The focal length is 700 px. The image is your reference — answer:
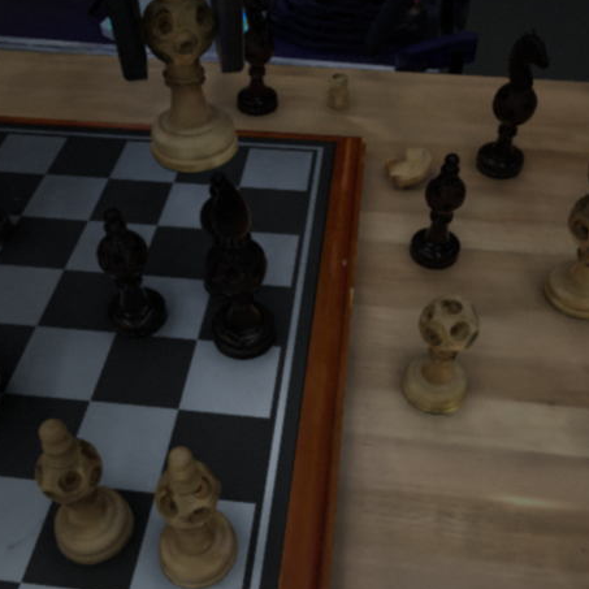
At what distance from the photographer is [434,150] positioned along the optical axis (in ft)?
1.541

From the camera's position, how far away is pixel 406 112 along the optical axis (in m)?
0.502

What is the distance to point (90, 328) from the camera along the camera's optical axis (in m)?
0.337

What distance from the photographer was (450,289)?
0.380 meters

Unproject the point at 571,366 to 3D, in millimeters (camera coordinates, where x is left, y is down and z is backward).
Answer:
(-135, 35, -343)

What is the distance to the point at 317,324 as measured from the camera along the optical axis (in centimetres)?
33.8

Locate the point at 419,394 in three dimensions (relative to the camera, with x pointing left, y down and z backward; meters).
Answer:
(-0.057, 0.046, -0.321)

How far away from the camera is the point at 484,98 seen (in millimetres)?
515

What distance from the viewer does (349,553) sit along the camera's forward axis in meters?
0.280

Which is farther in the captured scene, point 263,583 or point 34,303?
point 34,303

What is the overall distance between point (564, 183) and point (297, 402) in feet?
0.813

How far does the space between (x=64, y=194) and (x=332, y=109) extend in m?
0.203

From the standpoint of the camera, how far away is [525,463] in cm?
30.6

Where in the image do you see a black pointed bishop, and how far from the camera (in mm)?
(242, 260), 286 mm

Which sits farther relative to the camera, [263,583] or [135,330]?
[135,330]

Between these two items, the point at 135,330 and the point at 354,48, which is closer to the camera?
the point at 135,330

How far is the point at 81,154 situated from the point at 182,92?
24.2 centimetres

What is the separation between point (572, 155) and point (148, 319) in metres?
0.306
